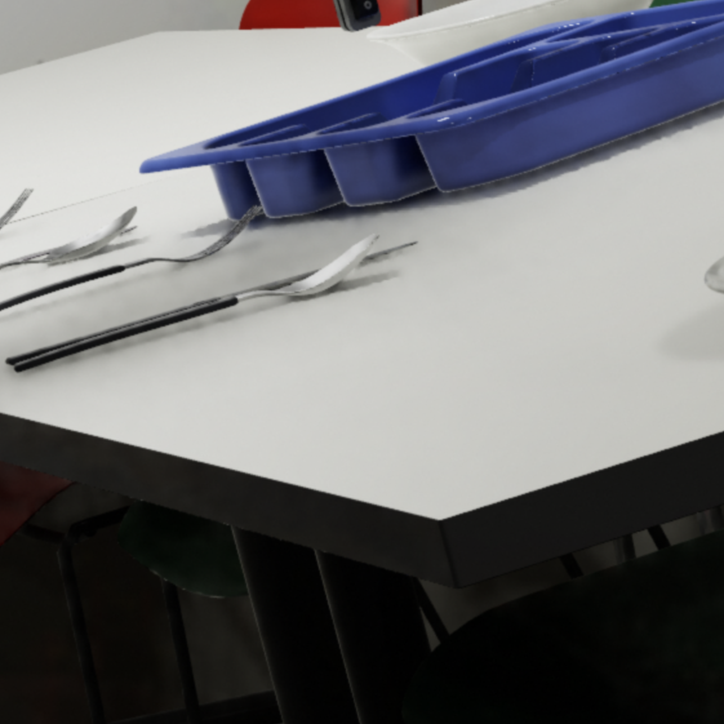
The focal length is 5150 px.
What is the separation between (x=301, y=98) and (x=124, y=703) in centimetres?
135.5

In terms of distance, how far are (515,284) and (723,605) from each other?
0.686 meters

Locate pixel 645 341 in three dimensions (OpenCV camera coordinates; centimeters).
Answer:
(11.3, -0.8, 206.0)

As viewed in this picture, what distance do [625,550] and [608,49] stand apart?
6.658ft

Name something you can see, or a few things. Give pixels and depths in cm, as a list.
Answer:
- blue cutlery tray (669, 65): 283.6 cm
- green chair (696, 654): 288.3 cm
- spoon (356, 252): 250.9 cm
- fork (221, 244): 277.4 cm

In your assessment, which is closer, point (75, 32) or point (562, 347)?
point (562, 347)

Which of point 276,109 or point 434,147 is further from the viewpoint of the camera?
point 276,109

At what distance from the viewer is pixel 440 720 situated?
2.994m

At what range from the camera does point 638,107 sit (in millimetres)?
2822

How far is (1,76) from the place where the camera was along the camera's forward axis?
15.417ft

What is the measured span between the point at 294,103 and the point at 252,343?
125.6 cm

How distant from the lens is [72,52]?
4836 mm

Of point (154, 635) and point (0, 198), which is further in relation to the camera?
point (154, 635)

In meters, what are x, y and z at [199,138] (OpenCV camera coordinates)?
(-0.111, -0.153, 3.525)

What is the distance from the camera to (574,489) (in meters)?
1.785

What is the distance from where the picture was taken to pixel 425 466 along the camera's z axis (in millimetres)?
1893

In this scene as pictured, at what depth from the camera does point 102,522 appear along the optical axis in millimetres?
4058

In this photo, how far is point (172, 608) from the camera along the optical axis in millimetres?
4022
